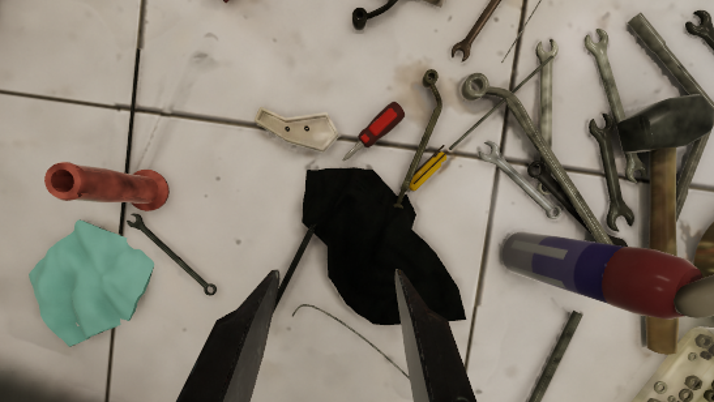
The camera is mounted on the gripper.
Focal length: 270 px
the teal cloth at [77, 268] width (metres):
0.11
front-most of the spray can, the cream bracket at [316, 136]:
spray can
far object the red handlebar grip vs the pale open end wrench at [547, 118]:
pale open end wrench
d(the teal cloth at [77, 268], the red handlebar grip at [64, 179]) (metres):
0.12
